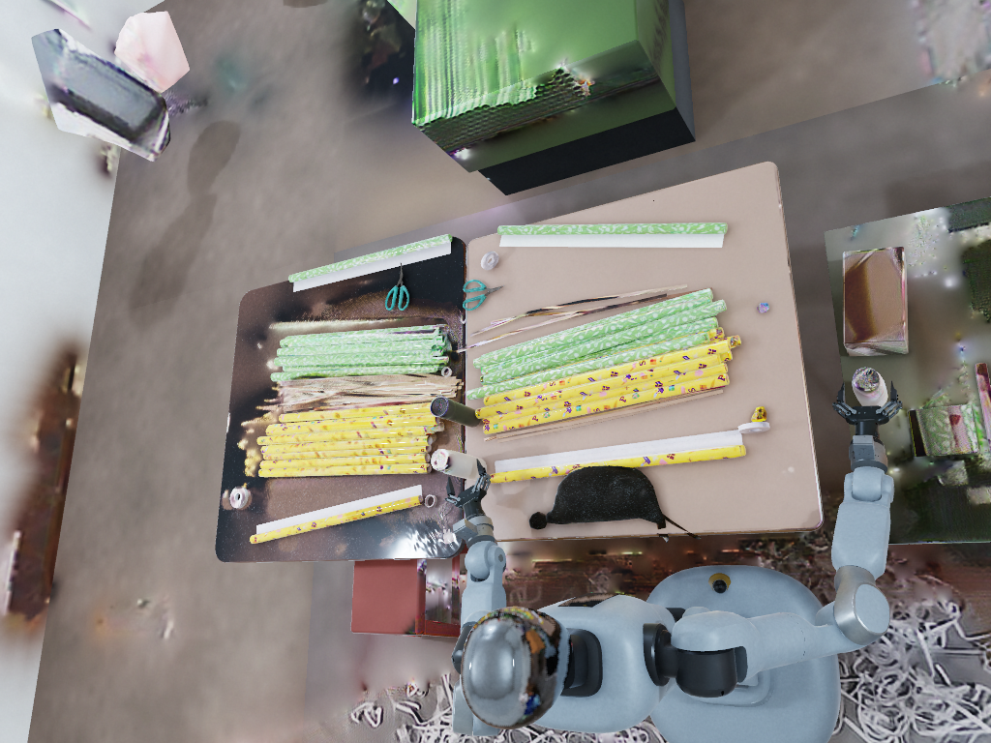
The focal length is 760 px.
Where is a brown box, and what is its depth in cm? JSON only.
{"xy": [878, 308], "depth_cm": 185.9}
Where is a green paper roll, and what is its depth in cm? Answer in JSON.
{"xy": [534, 237], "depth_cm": 229.2}
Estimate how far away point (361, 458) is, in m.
2.40
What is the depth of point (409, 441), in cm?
228.1
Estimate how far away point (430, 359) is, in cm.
233.9
